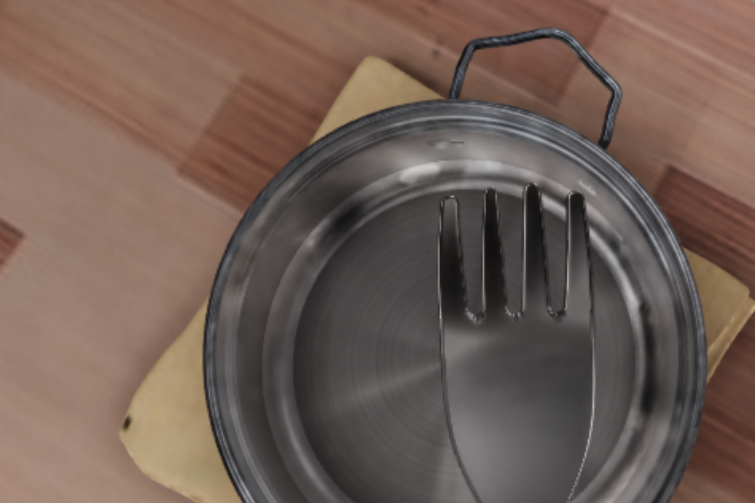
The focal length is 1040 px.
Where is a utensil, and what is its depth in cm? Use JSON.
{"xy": [497, 374], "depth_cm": 16.1}
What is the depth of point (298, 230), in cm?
22.9
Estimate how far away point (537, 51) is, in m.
0.27
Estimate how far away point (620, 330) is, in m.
0.23
